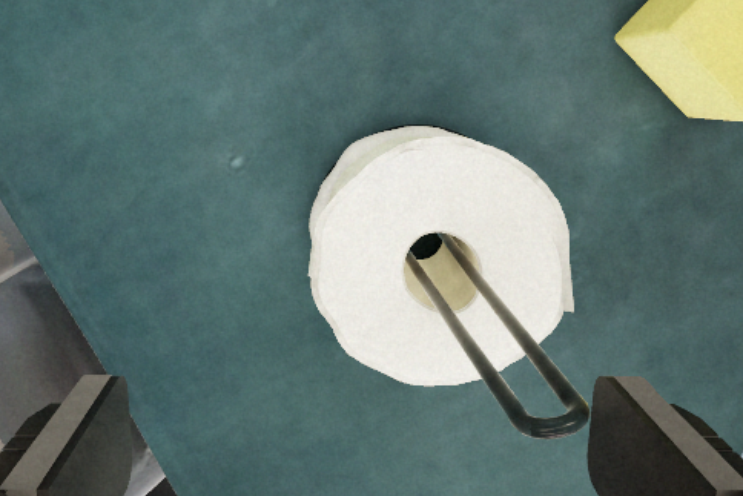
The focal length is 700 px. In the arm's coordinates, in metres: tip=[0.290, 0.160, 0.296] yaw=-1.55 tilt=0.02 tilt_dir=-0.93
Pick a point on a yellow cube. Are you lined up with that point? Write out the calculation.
Yellow cube: at (722, 39)
Where the gripper would land: (326, 168)
Gap right in the picture ≈ 0.200 m
Gap up in the picture ≈ 0.077 m
Picture right, in the arm's axes = (cos(yaw), sin(yaw)) = (cos(-1.55), sin(-1.55)) = (0.021, -1.000)
Picture up, in the arm's axes = (-sin(yaw), cos(yaw)) = (1.000, 0.021)
Move = gap right × picture right + gap up × picture up = 0.200 × (0.021, -1.000) + 0.077 × (1.000, 0.021) = (0.081, -0.198) m
Target = tip + move = (0.290, 0.160) + (0.081, -0.198) = (0.371, -0.038) m
Distance to move = √(0.081² + (-0.198)²) = 0.214 m
Lined up (within 0.02 m)? 0.214 ≥ 0.02, so no
